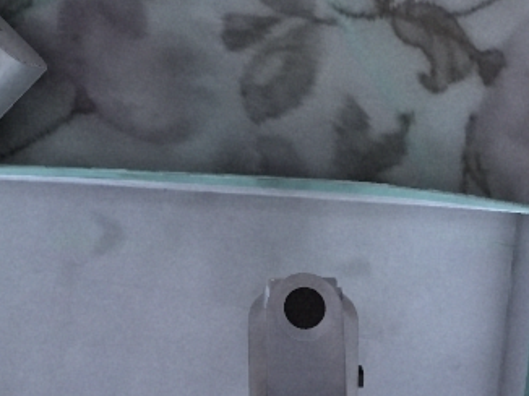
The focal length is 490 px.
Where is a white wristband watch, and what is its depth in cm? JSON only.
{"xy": [318, 370], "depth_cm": 11.7}
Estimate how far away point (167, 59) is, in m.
0.188
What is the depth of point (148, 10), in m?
0.186
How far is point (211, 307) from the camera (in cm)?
19.8
